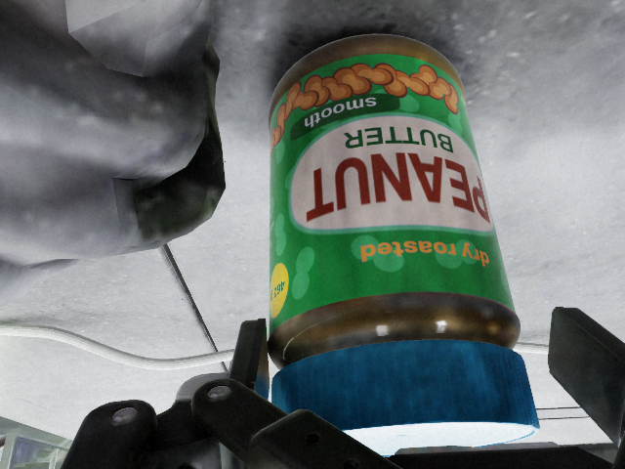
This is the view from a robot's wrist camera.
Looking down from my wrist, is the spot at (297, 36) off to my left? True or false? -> true
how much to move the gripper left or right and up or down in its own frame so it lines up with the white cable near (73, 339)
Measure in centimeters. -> left: 21.4 and down: 11.4
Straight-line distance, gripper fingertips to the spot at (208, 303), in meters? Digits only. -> 0.242
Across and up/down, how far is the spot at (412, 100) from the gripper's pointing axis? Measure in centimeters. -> right: 0.2 and up: 7.1
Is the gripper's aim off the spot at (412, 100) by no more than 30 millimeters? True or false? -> false
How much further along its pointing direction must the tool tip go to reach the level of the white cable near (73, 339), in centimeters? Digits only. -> 22.2
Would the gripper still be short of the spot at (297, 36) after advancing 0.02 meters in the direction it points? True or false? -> true
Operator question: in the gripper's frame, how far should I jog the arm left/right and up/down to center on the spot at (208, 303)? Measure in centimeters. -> left: 10.2 and down: 7.7
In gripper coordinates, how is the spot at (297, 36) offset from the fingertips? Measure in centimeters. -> left: 3.3, up: 9.2 and forward: 3.1
